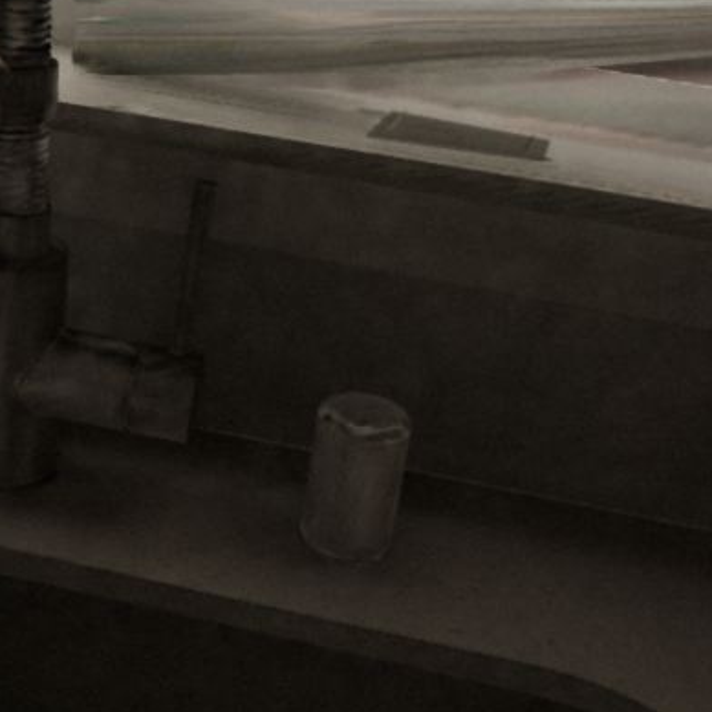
Operator: How far away from the viewer does pixel <15, 420> sit?
Robot: 43.4 centimetres
Operator: Which is farther from the spot the photo was taken from, pixel <147, 275> or the tap lever located at <176, 374>?
Robot: pixel <147, 275>
Operator: What's the camera's distance to the faucet located at <21, 280>?
Robot: 40.3 centimetres
